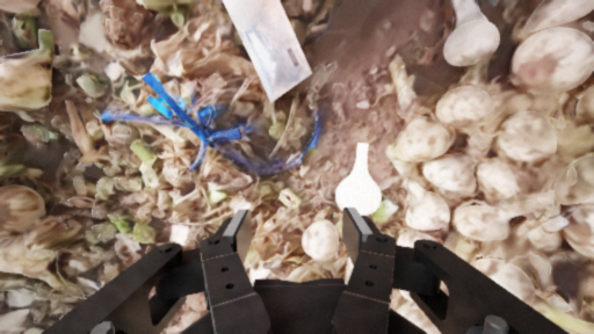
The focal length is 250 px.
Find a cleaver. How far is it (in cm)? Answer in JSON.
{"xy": [269, 16], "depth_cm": 23.8}
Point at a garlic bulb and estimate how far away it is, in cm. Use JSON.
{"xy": [324, 240], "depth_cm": 25.7}
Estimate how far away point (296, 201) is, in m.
0.30
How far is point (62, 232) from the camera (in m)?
0.28
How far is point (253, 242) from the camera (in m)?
0.28
